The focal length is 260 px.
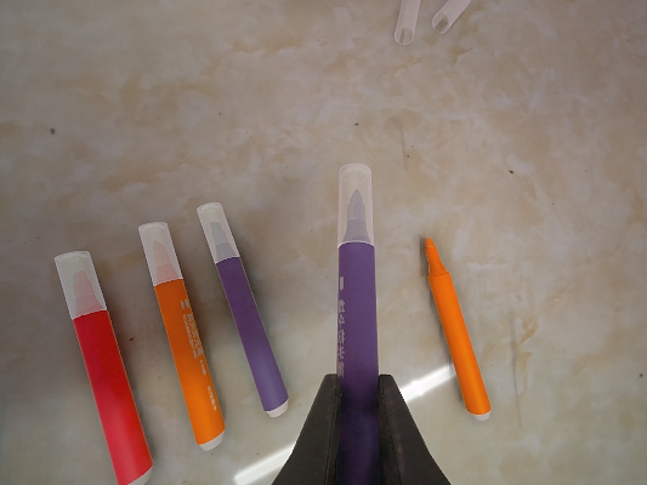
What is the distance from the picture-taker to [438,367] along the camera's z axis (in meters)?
0.18

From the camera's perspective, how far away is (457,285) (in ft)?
0.61

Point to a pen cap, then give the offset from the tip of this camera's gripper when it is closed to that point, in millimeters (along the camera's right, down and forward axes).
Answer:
(83, 294), offset (-146, -23, 69)

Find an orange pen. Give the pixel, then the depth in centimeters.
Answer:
(457, 324), 16.6 centimeters

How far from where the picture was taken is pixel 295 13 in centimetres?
20.7

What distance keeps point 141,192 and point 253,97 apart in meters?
0.10

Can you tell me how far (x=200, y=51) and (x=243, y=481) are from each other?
0.947 feet

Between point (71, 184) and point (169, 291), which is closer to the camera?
point (169, 291)

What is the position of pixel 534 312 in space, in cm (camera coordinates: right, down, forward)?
(16.3, 5.4, 18.4)

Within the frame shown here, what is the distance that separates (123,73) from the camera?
194mm

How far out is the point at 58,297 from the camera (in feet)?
0.57

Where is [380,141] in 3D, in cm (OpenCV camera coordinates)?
(4.6, -7.7, 19.7)

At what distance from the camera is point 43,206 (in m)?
0.18

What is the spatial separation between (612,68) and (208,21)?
0.35 m

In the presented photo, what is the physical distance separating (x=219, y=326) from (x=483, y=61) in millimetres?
293

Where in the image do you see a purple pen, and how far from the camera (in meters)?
[236,292], 0.163 meters

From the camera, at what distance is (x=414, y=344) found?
0.584 ft

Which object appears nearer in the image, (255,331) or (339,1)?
(255,331)

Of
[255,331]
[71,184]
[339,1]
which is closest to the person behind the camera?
[255,331]

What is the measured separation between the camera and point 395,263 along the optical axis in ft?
0.61
